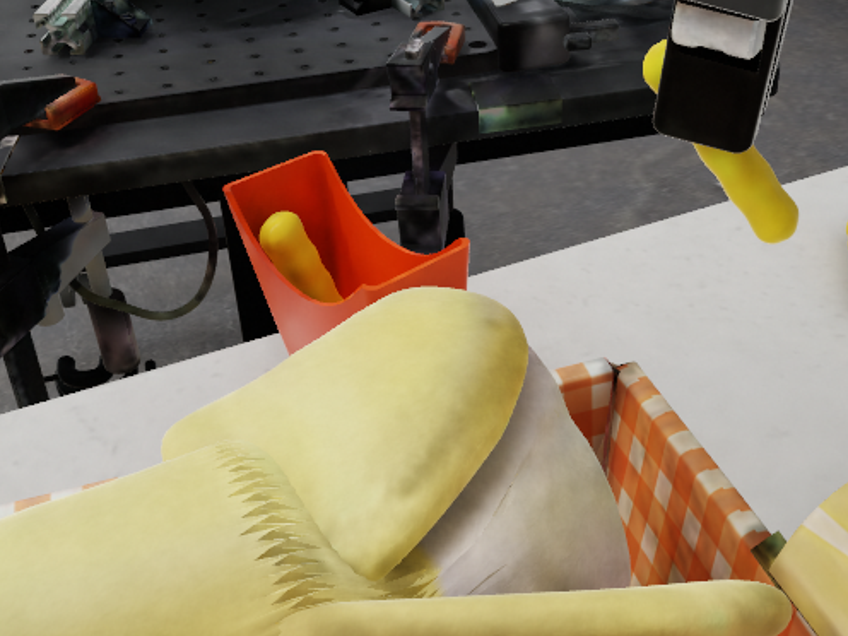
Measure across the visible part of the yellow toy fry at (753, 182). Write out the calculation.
Actual size ≈ 1.2 cm
Edges: (730, 199), (772, 169)
Apparent size = √((772 - 730)² + (199 - 169)²) = 52 px
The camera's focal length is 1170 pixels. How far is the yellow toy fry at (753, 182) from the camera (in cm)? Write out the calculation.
Depth = focal length × actual size / apparent size = 1170 × 1.2 / 52 = 27.0 cm
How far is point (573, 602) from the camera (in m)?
0.13
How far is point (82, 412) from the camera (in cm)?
36.4
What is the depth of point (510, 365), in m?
0.16
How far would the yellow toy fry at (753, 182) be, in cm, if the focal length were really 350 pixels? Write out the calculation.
Depth = focal length × actual size / apparent size = 350 × 1.2 / 52 = 8.1 cm
